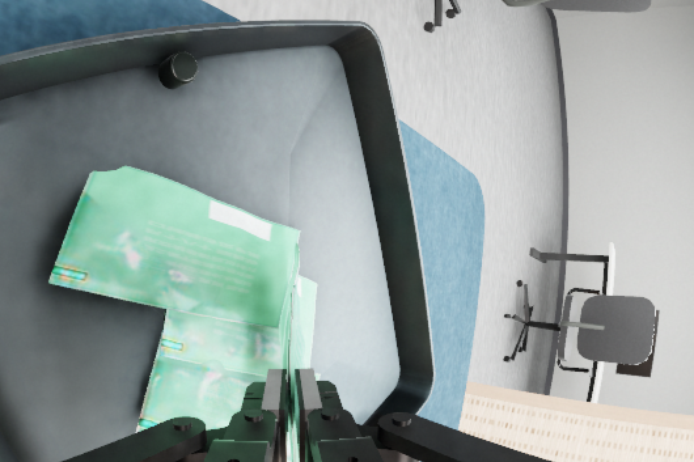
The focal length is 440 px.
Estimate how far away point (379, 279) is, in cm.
30.3
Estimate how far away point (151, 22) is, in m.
0.177
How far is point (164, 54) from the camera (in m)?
0.166
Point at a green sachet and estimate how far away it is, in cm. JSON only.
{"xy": [174, 254], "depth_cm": 17.8}
